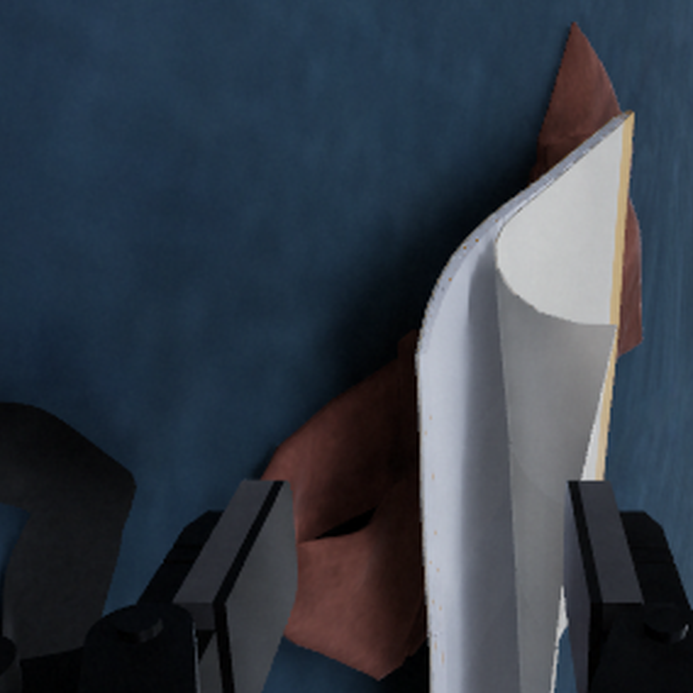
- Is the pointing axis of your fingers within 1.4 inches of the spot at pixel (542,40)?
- No.
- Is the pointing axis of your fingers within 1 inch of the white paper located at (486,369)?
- Yes.
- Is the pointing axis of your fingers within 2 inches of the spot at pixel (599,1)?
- No.
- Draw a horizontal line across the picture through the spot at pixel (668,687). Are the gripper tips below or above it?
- The gripper tips appear above the spot at pixel (668,687) in the picture.
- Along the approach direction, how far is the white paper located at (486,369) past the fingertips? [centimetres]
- 9.9 centimetres or so.
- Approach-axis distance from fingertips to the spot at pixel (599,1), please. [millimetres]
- Roughly 228 millimetres.
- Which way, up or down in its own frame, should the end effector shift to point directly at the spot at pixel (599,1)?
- Move the gripper up.
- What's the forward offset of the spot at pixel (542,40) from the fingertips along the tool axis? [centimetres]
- About 18.8 centimetres, forward only.
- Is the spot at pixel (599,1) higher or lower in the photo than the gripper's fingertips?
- The spot at pixel (599,1) is higher in the photo.
